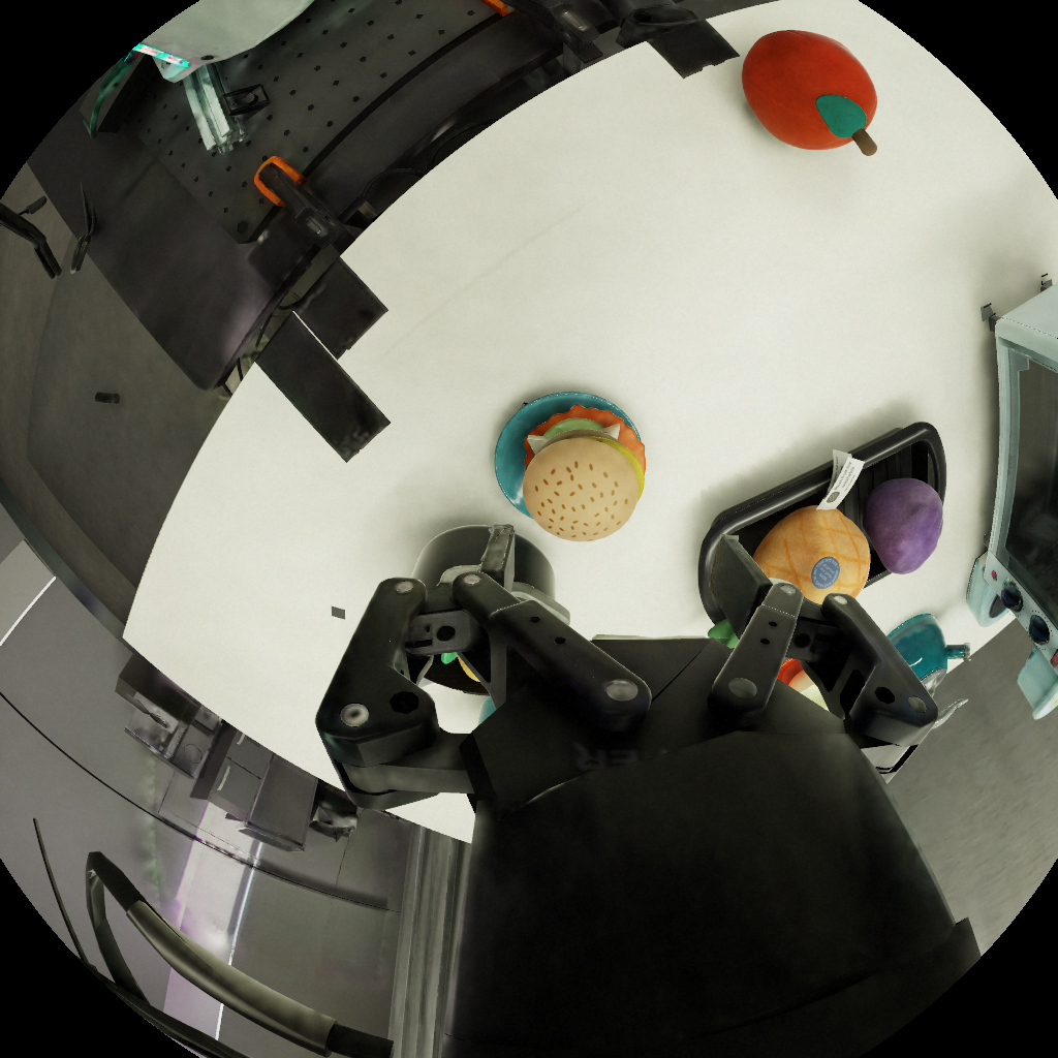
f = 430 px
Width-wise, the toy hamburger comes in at 2.7 inches.
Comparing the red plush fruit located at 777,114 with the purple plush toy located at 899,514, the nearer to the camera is the red plush fruit.
